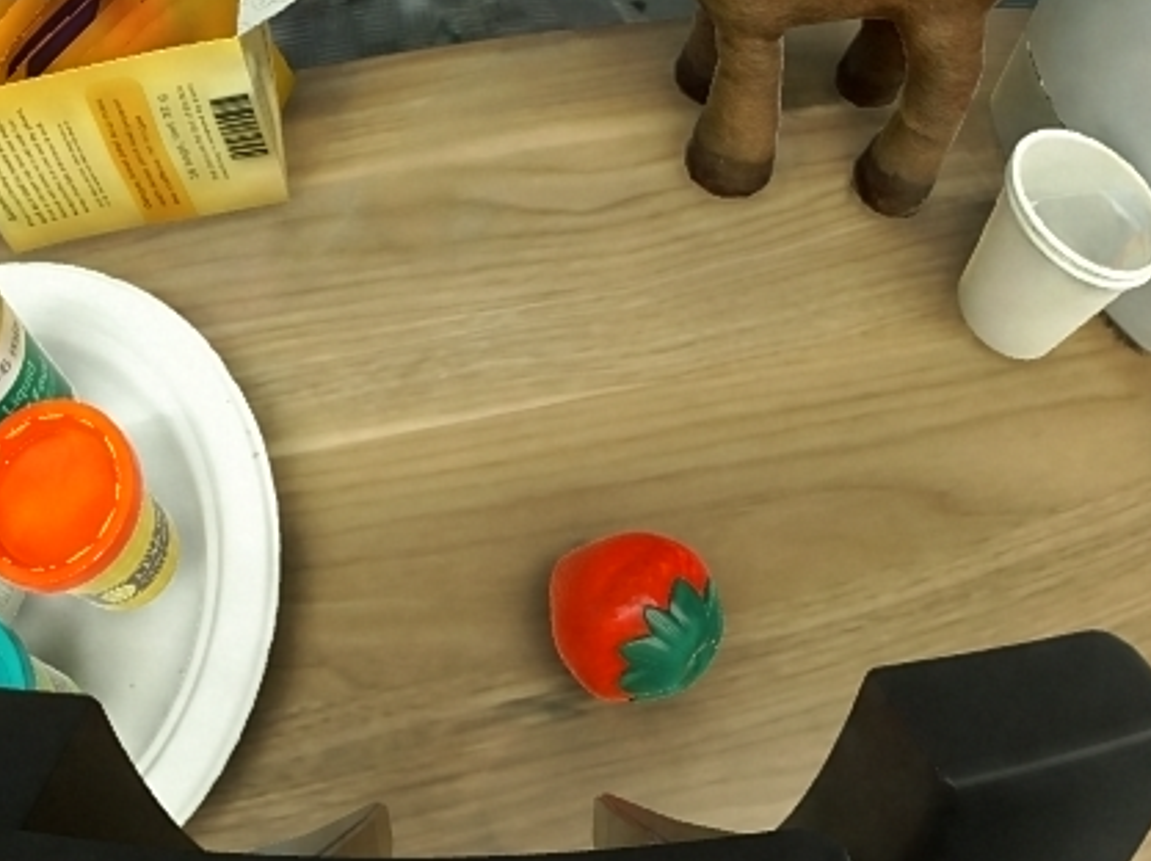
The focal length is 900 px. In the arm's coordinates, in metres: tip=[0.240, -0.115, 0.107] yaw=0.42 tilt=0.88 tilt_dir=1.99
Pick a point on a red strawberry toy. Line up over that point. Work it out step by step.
Red strawberry toy: at (614, 636)
Spot straight below the gripper: (492, 816)
Gap right in the picture ~ 0.031 m
Gap up in the picture ~ 0.042 m
Picture right, in the arm's axes = (cos(yaw), sin(yaw)) = (cos(0.42), sin(0.42)) = (0.913, 0.408)
Picture up, in the arm's axes = (-sin(yaw), cos(yaw)) = (-0.408, 0.913)
Move = gap right * picture right + gap up * picture up = 0.031 * (0.913, 0.408) + 0.042 * (-0.408, 0.913) = (0.011, 0.051) m
Target = tip + move = (0.240, -0.115) + (0.011, 0.051) = (0.251, -0.064) m
Distance to move = sqrt(0.011**2 + 0.051**2) = 0.052 m
Already lined up (within 0.02 m)? 0.052 >= 0.02, so no
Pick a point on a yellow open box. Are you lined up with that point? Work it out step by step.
Yellow open box: at (161, 139)
Spot straight below the gripper: (492, 816)
Gap right in the picture ~ -0.101 m
Gap up in the picture ~ 0.202 m
Picture right, in the arm's axes = (cos(yaw), sin(yaw)) = (cos(0.42), sin(0.42)) = (0.913, 0.408)
Picture up, in the arm's axes = (-sin(yaw), cos(yaw)) = (-0.408, 0.913)
Move = gap right * picture right + gap up * picture up = -0.101 * (0.913, 0.408) + 0.202 * (-0.408, 0.913) = (-0.175, 0.143) m
Target = tip + move = (0.240, -0.115) + (-0.175, 0.143) = (0.065, 0.028) m
Distance to move = sqrt((-0.175)**2 + 0.143**2) = 0.226 m
Lined up (within 0.02 m)? 0.226 >= 0.02, so no
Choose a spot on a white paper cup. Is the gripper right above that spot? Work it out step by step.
White paper cup: at (1047, 280)
Spot straight below the gripper: (492, 816)
Gap right in the picture ~ 0.180 m
Gap up in the picture ~ 0.135 m
Picture right, in the arm's axes = (cos(yaw), sin(yaw)) = (cos(0.42), sin(0.42)) = (0.913, 0.408)
Picture up, in the arm's axes = (-sin(yaw), cos(yaw)) = (-0.408, 0.913)
Move = gap right * picture right + gap up * picture up = 0.180 * (0.913, 0.408) + 0.135 * (-0.408, 0.913) = (0.109, 0.197) m
Target = tip + move = (0.240, -0.115) + (0.109, 0.197) = (0.349, 0.082) m
Distance to move = sqrt(0.109**2 + 0.197**2) = 0.225 m
Lined up (within 0.02 m)? 0.225 >= 0.02, so no
